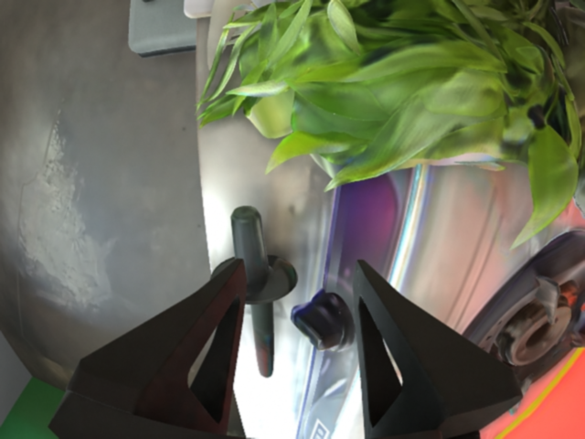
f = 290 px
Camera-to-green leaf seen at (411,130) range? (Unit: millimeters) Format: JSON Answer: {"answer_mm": 110}
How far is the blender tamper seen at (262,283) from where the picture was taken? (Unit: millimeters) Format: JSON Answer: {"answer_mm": 237}
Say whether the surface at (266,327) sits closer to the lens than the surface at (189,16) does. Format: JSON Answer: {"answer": false}
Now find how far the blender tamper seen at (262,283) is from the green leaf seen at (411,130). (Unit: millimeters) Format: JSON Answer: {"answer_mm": 174}
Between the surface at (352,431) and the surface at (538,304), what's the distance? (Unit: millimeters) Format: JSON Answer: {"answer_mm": 224}
